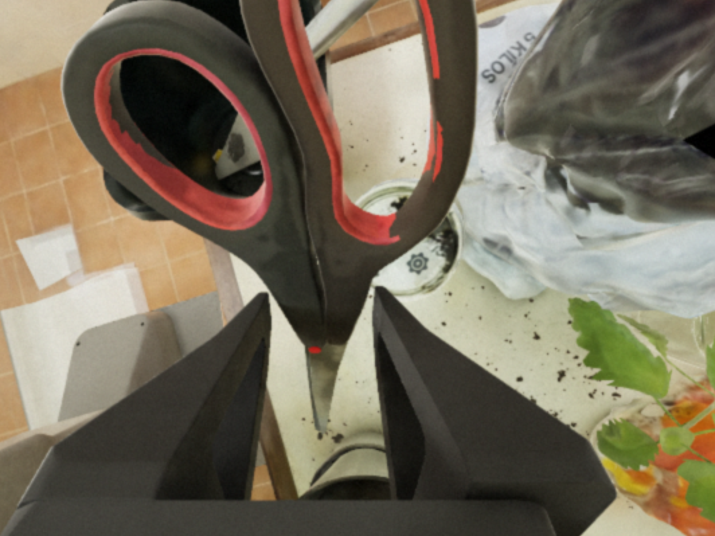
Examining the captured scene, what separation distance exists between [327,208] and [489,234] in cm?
25.6

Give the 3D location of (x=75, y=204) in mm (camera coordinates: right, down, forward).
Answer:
(-1028, -230, 1368)

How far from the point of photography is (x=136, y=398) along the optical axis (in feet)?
0.218

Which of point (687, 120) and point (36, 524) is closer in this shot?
point (36, 524)

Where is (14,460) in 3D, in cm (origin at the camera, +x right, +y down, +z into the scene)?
(-34.1, 19.0, 36.6)

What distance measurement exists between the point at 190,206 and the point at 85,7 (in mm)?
1608

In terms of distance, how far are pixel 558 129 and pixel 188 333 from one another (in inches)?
42.04

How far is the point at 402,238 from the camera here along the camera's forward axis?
0.322 ft

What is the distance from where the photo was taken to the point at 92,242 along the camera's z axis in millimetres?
1360

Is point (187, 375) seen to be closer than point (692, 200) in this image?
Yes

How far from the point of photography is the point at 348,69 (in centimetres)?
43.3

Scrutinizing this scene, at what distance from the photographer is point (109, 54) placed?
62 millimetres

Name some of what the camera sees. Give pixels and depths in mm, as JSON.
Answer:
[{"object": "green leaf", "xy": [620, 450], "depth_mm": 264}]

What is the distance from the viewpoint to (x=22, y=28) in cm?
119.1

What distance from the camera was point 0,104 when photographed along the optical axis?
1.389 meters

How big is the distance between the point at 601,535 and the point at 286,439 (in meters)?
0.321

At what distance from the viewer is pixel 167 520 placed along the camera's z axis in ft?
0.157
